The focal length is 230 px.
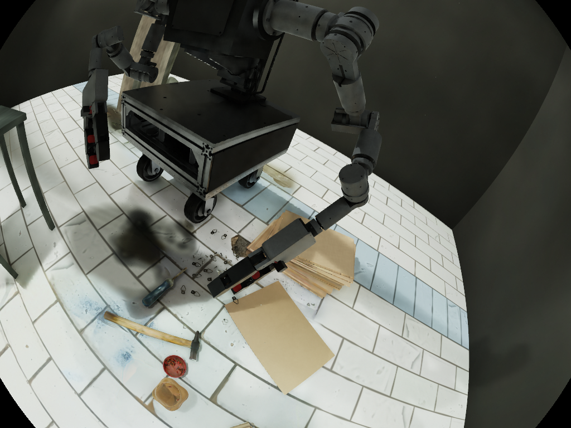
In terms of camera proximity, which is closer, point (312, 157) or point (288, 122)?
point (288, 122)

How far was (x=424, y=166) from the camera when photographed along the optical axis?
5.130 feet

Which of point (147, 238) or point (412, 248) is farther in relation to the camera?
point (412, 248)

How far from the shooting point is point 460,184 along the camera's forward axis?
4.808ft

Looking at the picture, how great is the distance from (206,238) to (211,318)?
302 millimetres

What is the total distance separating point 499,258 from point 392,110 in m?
1.293

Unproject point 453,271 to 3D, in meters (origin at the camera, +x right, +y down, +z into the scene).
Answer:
(1.137, 0.390, 1.207)

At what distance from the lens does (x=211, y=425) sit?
369 millimetres

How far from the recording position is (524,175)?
903 millimetres

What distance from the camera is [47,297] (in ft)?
1.253

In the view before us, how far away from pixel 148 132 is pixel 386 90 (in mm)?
1595

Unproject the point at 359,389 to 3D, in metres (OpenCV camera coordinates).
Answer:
(0.237, 0.565, 0.548)

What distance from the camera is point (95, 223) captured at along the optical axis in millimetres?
635

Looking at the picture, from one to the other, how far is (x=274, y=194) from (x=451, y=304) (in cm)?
117.4

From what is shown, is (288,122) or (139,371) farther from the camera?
(288,122)

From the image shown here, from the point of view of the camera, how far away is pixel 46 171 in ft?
2.156

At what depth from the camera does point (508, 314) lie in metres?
0.644
